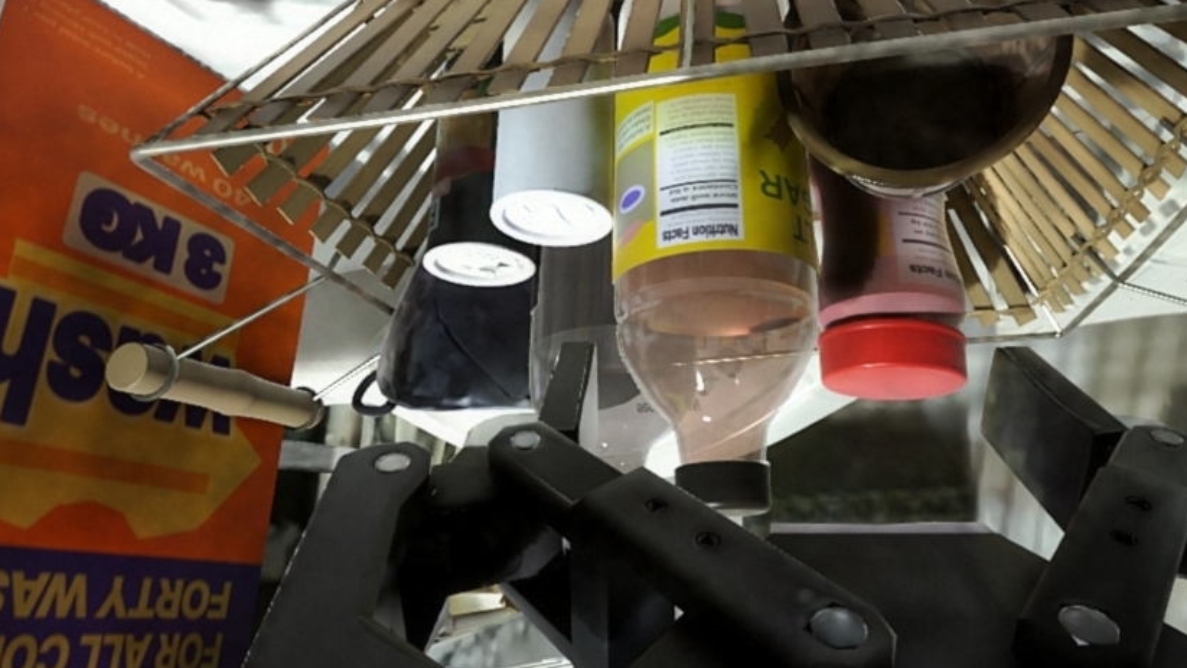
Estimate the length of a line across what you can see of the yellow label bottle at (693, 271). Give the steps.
Physical size ≈ 6.4 cm
Opposite edges: (613, 275), (817, 266)
Size in the image = √((817 − 613)² + (275 − 266)²) = 204 px
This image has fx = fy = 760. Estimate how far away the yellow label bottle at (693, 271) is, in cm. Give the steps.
Distance = focal length × physical size / size in the image = 760 × 6.4 / 204 = 23.8 cm
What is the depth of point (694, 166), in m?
0.23
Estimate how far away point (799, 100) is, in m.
0.27
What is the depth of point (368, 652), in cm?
7.6
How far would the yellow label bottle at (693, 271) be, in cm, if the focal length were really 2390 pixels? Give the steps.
Distance = focal length × physical size / size in the image = 2390 × 6.4 / 204 = 75.0 cm
